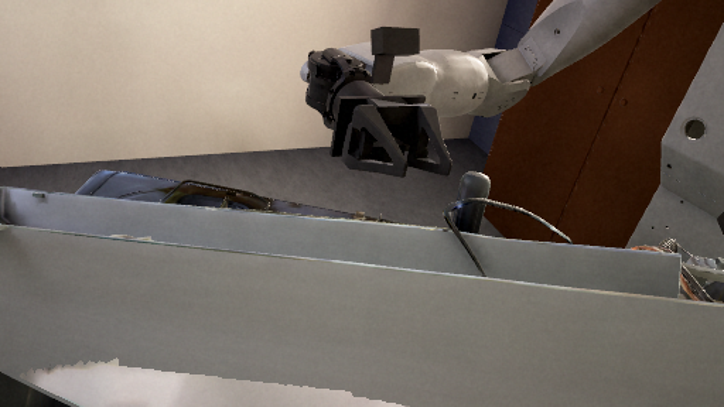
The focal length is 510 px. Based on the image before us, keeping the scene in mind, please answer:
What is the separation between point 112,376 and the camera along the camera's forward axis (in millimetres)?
301

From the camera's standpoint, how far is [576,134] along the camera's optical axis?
2181 mm

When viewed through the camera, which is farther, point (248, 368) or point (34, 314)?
point (34, 314)

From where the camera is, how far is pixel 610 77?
199.9 centimetres

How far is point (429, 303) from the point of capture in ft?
0.86

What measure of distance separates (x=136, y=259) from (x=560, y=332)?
0.754ft

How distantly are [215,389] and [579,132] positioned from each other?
216.7 centimetres

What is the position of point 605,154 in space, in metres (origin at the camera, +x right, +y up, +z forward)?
(0.980, 0.196, 2.055)

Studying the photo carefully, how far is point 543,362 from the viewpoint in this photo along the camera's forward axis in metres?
0.26

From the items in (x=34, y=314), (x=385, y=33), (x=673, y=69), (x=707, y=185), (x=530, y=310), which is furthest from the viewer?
(x=673, y=69)

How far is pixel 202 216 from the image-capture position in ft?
1.27

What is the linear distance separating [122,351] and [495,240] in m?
0.25

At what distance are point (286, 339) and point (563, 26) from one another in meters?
0.77

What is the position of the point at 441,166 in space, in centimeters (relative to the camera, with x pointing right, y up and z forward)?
(7.7, 3.6, 49.5)

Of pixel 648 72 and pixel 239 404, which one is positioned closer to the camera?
pixel 239 404

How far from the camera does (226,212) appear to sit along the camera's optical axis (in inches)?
15.13

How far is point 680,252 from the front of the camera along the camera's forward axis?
73.7cm

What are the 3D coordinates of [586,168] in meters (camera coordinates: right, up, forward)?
(0.944, 0.146, 2.152)

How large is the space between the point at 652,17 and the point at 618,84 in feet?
0.85

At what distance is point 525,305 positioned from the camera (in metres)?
0.25

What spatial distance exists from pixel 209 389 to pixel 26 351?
125mm

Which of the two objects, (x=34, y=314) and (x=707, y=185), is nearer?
(x=34, y=314)

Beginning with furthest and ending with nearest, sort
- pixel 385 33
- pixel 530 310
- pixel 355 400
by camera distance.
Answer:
pixel 385 33
pixel 355 400
pixel 530 310
